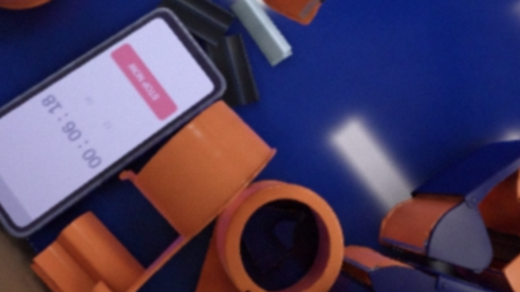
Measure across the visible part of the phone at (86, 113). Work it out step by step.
Real size ≈ 8.0 cm
Edge pixels: (56, 72), (124, 166)
Apparent size = √((124 - 56)² + (166 - 72)²) = 116 px
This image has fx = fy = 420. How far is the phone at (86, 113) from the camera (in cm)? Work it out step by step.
Distance = focal length · real size / apparent size = 420 · 8.0 / 116 = 29.0 cm
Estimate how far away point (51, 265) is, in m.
0.26
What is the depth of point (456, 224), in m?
0.26
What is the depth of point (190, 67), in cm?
30.7
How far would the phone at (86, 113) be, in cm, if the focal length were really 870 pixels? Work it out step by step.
Distance = focal length · real size / apparent size = 870 · 8.0 / 116 = 60.0 cm
